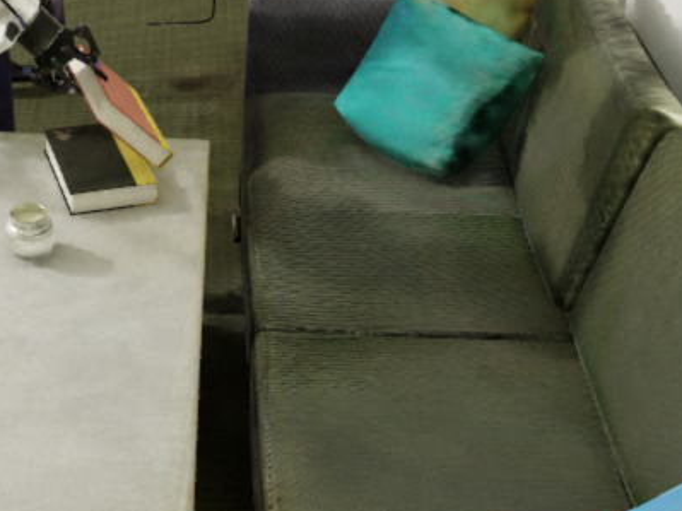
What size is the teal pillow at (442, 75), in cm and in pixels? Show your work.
True size ~ 30.3 cm
Opposite edges: (393, 161), (474, 20)
Size in pixels = sqrt((474 - 393)**2 + (161 - 20)**2) = 163 px
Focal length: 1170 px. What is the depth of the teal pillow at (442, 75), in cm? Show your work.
Depth = focal length * true size / size in pixels = 1170 * 30.3 / 163 = 217.5 cm
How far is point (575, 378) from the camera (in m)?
1.870
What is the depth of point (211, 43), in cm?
371.2
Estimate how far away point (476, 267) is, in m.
2.062
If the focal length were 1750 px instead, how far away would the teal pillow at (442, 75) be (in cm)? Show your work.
Depth = focal length * true size / size in pixels = 1750 * 30.3 / 163 = 325.3 cm
